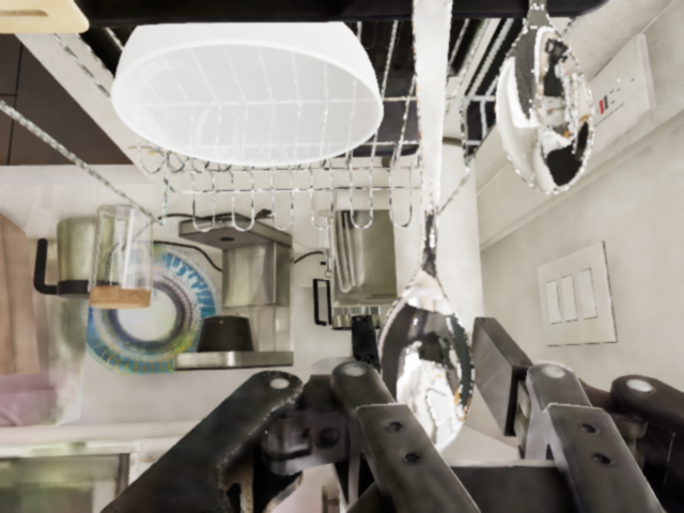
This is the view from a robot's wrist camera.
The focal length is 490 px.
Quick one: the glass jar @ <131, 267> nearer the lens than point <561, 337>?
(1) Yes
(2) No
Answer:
2
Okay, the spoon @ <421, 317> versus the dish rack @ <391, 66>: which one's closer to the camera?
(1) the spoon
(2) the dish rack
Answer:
1
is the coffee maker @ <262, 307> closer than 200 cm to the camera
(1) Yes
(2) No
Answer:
1
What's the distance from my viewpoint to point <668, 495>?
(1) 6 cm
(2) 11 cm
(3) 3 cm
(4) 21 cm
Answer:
2
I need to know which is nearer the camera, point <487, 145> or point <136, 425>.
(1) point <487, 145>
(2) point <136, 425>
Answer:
1
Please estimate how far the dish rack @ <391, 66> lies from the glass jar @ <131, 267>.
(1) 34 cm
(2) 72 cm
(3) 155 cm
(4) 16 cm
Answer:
2
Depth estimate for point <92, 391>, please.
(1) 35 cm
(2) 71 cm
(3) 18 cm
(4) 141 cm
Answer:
4
